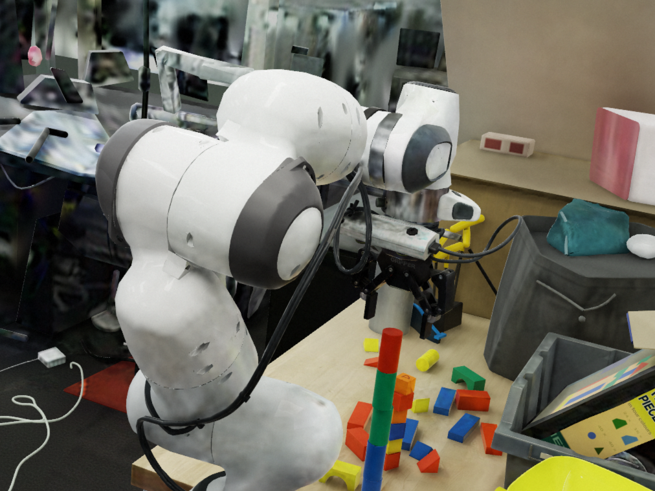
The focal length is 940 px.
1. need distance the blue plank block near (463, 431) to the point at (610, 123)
90 cm
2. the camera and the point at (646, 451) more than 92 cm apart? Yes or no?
yes
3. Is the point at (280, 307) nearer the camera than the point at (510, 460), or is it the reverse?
the point at (510, 460)
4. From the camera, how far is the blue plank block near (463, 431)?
168 cm
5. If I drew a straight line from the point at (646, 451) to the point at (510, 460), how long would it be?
21 cm
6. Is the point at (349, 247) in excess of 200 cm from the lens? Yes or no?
yes
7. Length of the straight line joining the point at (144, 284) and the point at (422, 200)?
51 cm
